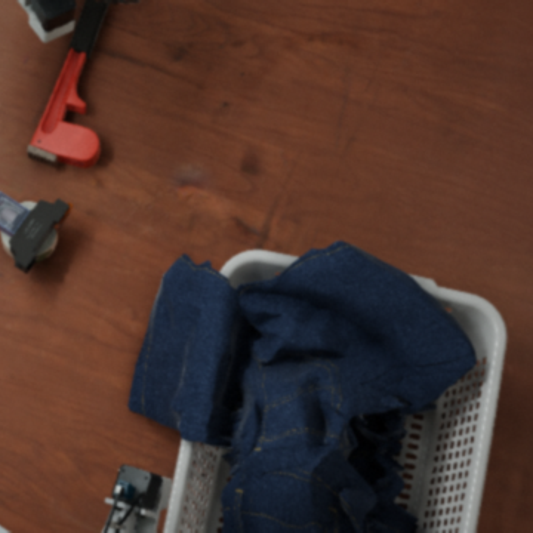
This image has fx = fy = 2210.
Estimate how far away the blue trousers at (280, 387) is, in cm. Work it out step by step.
Actual span ≈ 29.4 cm
Edges: (132, 387), (448, 387)
Span in the image = 448 − 132 = 316 px
Distance from the camera = focal length × actual span / span in the image = 2210 × 29.4 / 316 = 205.6 cm
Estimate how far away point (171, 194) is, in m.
2.123
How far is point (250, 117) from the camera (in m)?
2.144
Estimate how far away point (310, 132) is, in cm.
214.2
